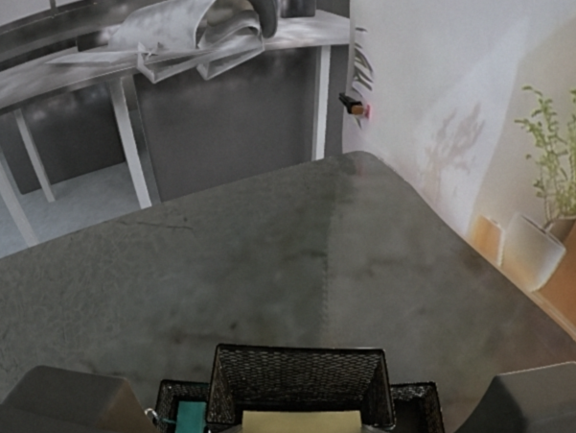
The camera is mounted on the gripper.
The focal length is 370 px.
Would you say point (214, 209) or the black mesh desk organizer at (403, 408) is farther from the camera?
Point (214, 209) is more distant.
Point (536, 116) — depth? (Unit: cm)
About 29.0 cm from the camera.
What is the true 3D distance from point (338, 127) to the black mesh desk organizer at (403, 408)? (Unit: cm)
Straight line: 162.0 cm.
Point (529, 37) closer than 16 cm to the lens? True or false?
false
